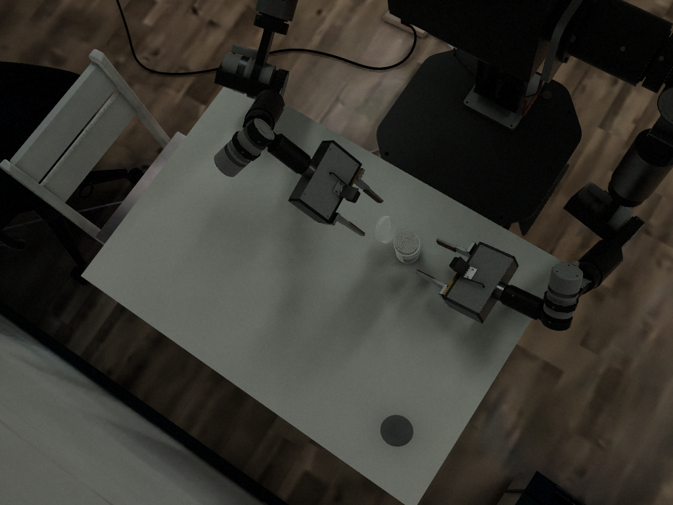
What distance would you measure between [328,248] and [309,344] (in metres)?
0.22

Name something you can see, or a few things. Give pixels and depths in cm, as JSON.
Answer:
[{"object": "white chair", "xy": [104, 135], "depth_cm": 192.4}]

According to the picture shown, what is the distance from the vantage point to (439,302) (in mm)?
1593

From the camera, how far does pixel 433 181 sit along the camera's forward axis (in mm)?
2135

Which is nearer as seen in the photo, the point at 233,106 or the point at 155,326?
the point at 155,326

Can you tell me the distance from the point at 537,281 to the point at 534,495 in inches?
20.54

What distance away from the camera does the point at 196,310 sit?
1654mm

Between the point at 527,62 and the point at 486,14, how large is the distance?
127 mm

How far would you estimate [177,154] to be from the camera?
5.822 ft

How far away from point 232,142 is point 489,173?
973 mm

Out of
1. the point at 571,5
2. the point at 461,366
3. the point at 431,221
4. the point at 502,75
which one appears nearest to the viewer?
the point at 571,5

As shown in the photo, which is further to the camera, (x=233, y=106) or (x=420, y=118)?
(x=420, y=118)

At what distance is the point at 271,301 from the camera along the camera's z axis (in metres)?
1.64

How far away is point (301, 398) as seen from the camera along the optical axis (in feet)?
5.14

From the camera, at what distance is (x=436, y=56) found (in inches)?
88.61

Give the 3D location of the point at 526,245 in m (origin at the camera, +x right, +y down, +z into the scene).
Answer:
(0.411, -0.015, 1.607)

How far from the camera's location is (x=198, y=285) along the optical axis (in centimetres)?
167.1

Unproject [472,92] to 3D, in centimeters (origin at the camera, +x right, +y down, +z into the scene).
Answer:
(40.2, -47.2, 218.4)
